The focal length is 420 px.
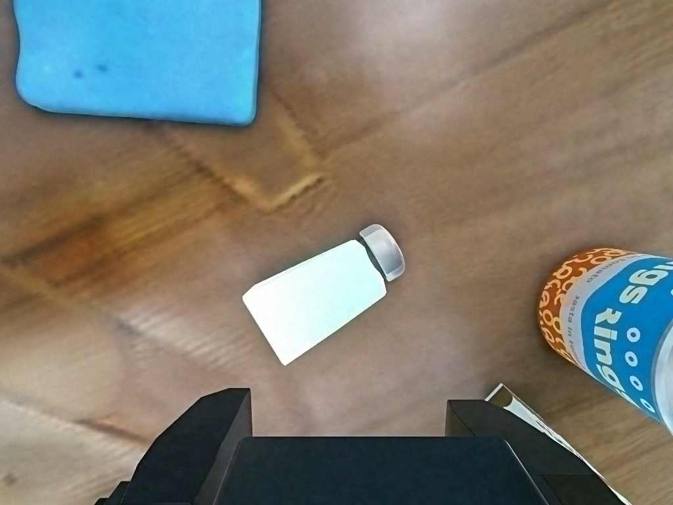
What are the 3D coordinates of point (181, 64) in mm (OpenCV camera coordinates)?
(-71, -86, 192)

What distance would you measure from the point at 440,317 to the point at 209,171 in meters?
0.140

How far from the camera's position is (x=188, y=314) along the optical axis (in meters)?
0.220

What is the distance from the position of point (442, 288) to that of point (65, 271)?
19.6cm

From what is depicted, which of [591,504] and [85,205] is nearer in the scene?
[591,504]

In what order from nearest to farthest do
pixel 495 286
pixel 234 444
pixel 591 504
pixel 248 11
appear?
pixel 591 504
pixel 234 444
pixel 248 11
pixel 495 286

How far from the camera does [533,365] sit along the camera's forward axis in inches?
8.74

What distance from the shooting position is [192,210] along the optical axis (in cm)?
21.2

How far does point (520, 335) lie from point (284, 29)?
194 millimetres

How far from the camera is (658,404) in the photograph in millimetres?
136

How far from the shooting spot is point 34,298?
0.219 m

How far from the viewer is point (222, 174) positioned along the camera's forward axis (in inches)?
8.23

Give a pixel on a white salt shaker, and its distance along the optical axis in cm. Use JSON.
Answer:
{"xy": [285, 315], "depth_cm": 18.4}

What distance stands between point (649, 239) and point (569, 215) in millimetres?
43

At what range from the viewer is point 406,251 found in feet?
0.701

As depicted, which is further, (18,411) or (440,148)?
(18,411)

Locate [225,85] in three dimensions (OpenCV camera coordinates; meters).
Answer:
(-0.052, -0.077, 0.194)

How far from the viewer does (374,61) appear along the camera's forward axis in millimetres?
201
